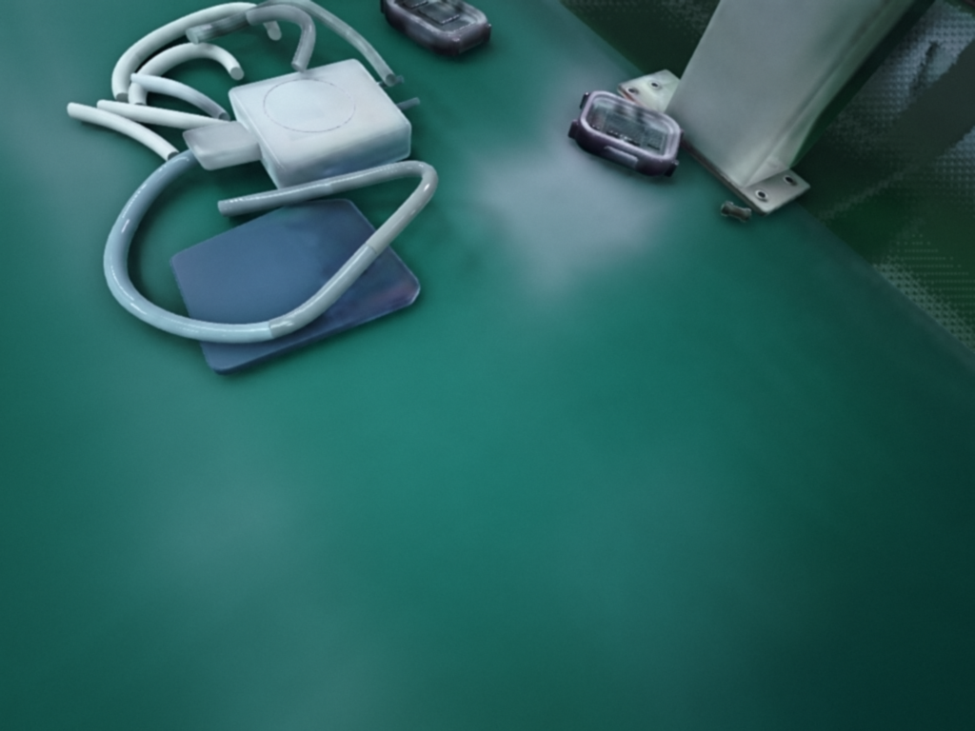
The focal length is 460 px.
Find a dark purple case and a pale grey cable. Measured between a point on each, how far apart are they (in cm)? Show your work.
Dark purple case: pixel (613, 128), depth ~ 20.4 cm
Pale grey cable: pixel (216, 144), depth ~ 15.4 cm
Difference across the image ~ 15.0 cm
Depth difference = 20.4 - 15.4 = 5.0 cm
Distance = sqrt(difference across the image**2 + depth difference**2) = sqrt(15.0**2 + 5.0**2) = 15.8 cm
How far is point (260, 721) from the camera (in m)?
0.096
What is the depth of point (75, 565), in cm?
10.4
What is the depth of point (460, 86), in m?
0.219
